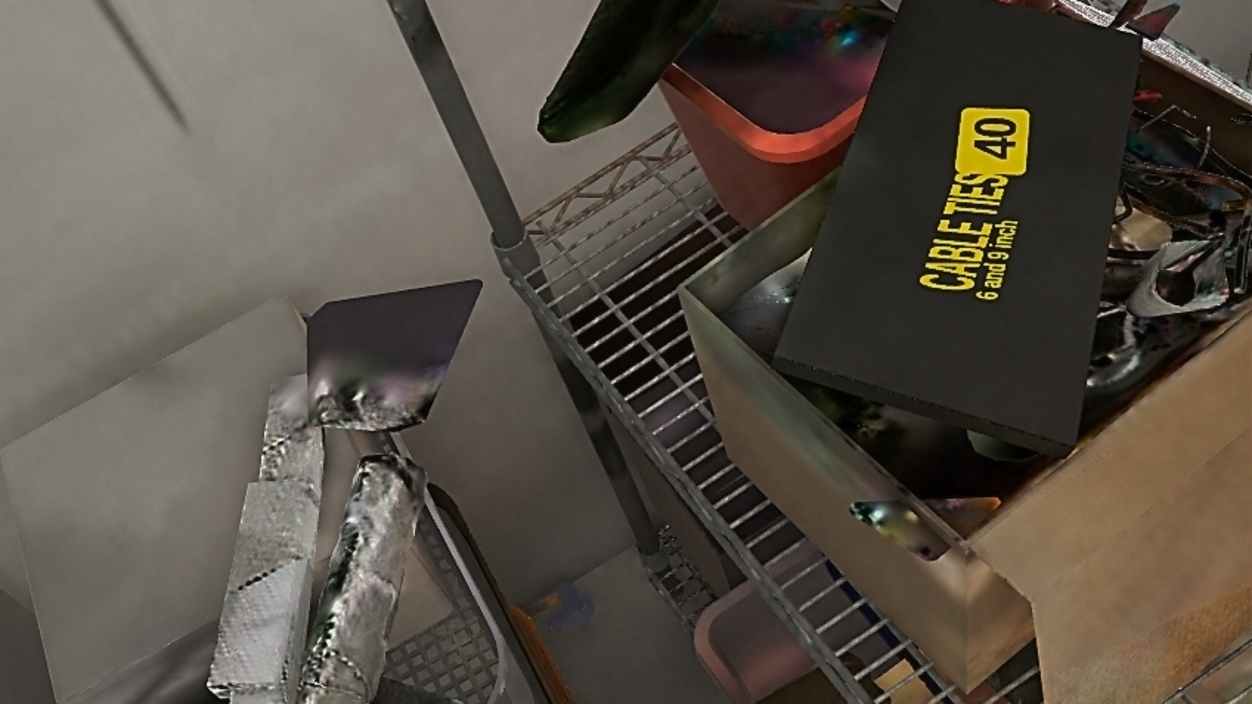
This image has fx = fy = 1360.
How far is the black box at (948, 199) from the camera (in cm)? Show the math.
Real span: about 14.3 cm
Edge pixels: (841, 167), (1108, 249)
Span in pixels = sqrt((1108 - 841)^2 + (249 - 167)^2) = 279 px
Depth = focal length * real span / span in pixels = 1360 * 14.3 / 279 = 69.7 cm
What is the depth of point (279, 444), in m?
0.970
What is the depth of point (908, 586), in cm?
79.7
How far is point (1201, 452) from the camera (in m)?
0.688
